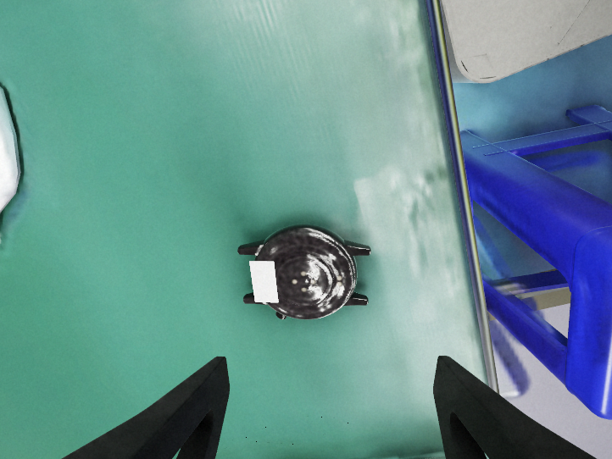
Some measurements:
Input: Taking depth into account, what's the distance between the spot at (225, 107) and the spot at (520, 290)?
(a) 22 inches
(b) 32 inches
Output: b
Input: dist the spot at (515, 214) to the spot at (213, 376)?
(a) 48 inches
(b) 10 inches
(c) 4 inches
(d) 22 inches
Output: d
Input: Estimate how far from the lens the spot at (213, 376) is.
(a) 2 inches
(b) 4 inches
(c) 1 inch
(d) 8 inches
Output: b
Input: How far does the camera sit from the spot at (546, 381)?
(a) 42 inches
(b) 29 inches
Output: a
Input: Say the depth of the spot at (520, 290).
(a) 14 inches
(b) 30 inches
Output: b
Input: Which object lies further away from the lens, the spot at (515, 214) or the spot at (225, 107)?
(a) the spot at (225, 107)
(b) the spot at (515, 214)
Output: b
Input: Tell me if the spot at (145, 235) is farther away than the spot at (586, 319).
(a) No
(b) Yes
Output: a
